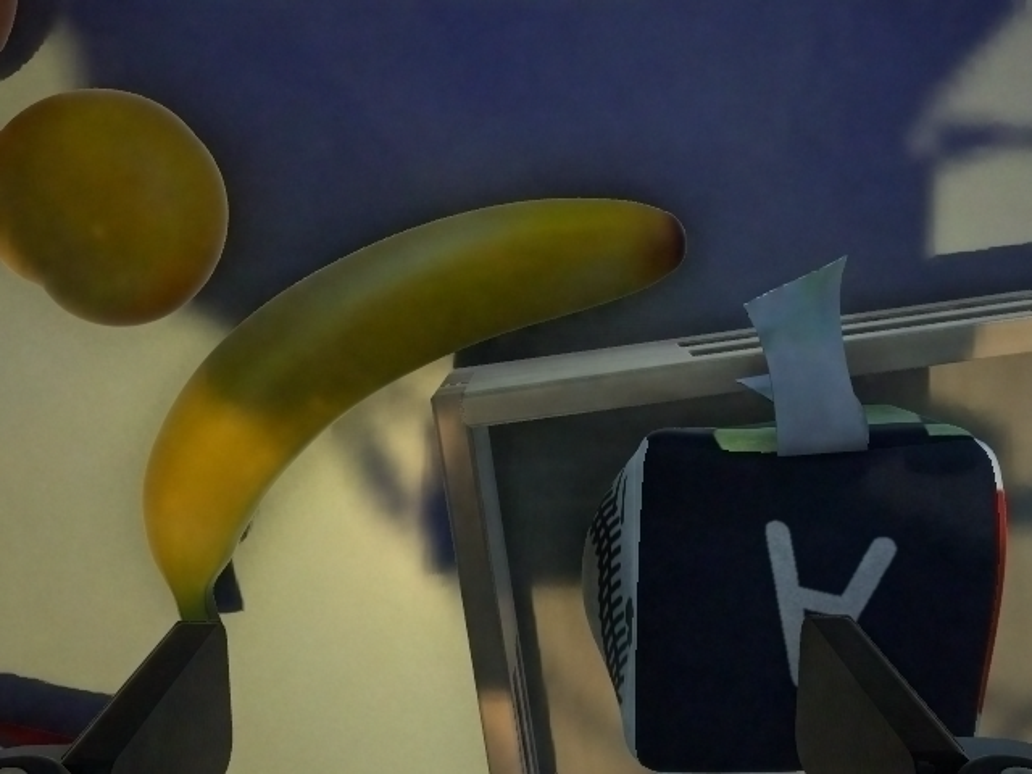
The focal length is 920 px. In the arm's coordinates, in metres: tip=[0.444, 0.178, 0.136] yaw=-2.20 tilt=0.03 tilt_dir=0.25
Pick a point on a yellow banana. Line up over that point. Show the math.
Yellow banana: pixel (428, 313)
Going straight down, the gripper lands at: (526, 459)
Gap right in the image ≈ -0.025 m
Gap up in the image ≈ 0.045 m
Image right, in the arm's axes = (cos(yaw), sin(yaw)) = (cos(-2.20), sin(-2.20)) = (-0.589, -0.808)
Image up, in the arm's axes = (-sin(yaw), cos(yaw)) = (0.808, -0.589)
Move = gap right * image right + gap up * image up = -0.025 * (-0.589, -0.808) + 0.045 * (0.808, -0.589) = (0.051, -0.006) m
Target = tip + move = (0.444, 0.178) + (0.051, -0.006) = (0.495, 0.172) m
Length of the move = sqrt(0.051^2 + (-0.006)^2) = 0.051 m
Lined up before the move (within 0.02 m)? 0.051 >= 0.02, so no
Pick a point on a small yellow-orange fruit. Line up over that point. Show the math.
Small yellow-orange fruit: pixel (104, 205)
Going straight down, the gripper lands at: (526, 459)
Gap right in the image ≈ -0.098 m
Gap up in the image ≈ 0.071 m
Image right, in the arm's axes = (cos(yaw), sin(yaw)) = (cos(-2.20), sin(-2.20)) = (-0.589, -0.808)
Image up, in the arm's axes = (-sin(yaw), cos(yaw)) = (0.808, -0.589)
Move = gap right * image right + gap up * image up = -0.098 * (-0.589, -0.808) + 0.071 * (0.808, -0.589) = (0.115, 0.037) m
Target = tip + move = (0.444, 0.178) + (0.115, 0.037) = (0.559, 0.215) m
Length of the move = sqrt(0.115^2 + 0.037^2) = 0.121 m
Lined up before the move (within 0.02 m)? 0.121 >= 0.02, so no
